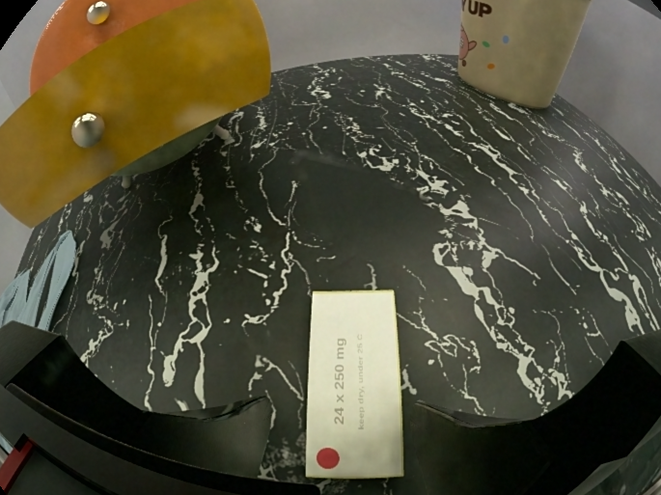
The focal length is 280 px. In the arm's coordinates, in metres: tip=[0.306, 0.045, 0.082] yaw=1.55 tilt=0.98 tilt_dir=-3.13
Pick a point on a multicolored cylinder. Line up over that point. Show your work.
Multicolored cylinder: at (99, 113)
Spot straight below the gripper: (341, 400)
Error right in the picture ≈ -0.138 m
Error up in the picture ≈ 0.119 m
Picture right, in the arm's axes = (cos(yaw), sin(yaw)) = (cos(1.55), sin(1.55)) = (0.021, 1.000)
Picture up, in the arm's axes = (-sin(yaw), cos(yaw)) = (-1.000, 0.021)
Move = error right · picture right + error up · picture up = -0.138 · (0.021, 1.000) + 0.119 · (-1.000, 0.021) = (-0.122, -0.136) m
Goal = tip + move = (0.306, 0.045) + (-0.122, -0.136) = (0.184, -0.091) m
Length of the move = √((-0.122)² + (-0.136)²) = 0.183 m
Lined up already (within 0.02 m)? 0.183 ≥ 0.02, so no
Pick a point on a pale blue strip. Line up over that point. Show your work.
Pale blue strip: at (61, 252)
Spot straight below the gripper: (341, 400)
Error right in the picture ≈ -0.360 m
Error up in the picture ≈ 0.125 m
Picture right, in the arm's axes = (cos(yaw), sin(yaw)) = (cos(1.55), sin(1.55)) = (0.021, 1.000)
Picture up, in the arm's axes = (-sin(yaw), cos(yaw)) = (-1.000, 0.021)
Move = error right · picture right + error up · picture up = -0.360 · (0.021, 1.000) + 0.125 · (-1.000, 0.021) = (-0.133, -0.357) m
Goal = tip + move = (0.306, 0.045) + (-0.133, -0.357) = (0.173, -0.312) m
Length of the move = √((-0.133)² + (-0.357)²) = 0.381 m
Lined up already (within 0.02 m)? 0.381 ≥ 0.02, so no
